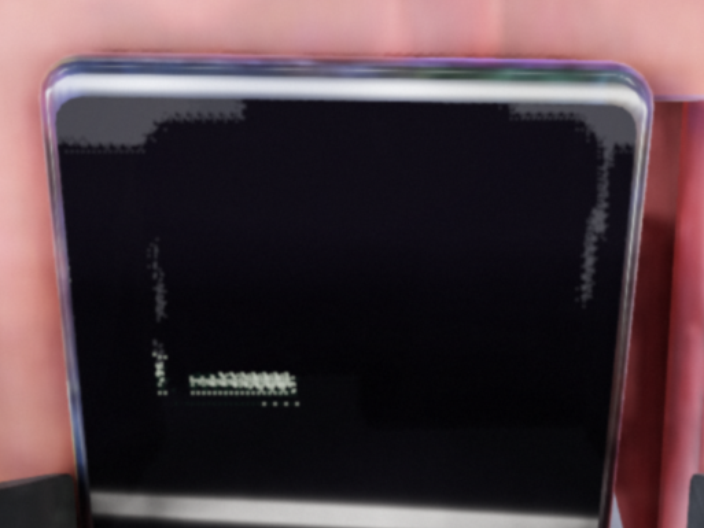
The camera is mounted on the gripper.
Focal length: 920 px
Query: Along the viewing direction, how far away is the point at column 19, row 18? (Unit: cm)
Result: 12.1 cm.
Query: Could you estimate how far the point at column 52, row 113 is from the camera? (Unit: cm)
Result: 11.5 cm.
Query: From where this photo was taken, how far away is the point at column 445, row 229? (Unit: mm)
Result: 119 mm.
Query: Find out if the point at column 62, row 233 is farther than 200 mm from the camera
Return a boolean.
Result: False
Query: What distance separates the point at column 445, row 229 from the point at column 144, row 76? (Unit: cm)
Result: 4.2 cm.
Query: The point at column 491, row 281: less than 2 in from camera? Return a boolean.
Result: False
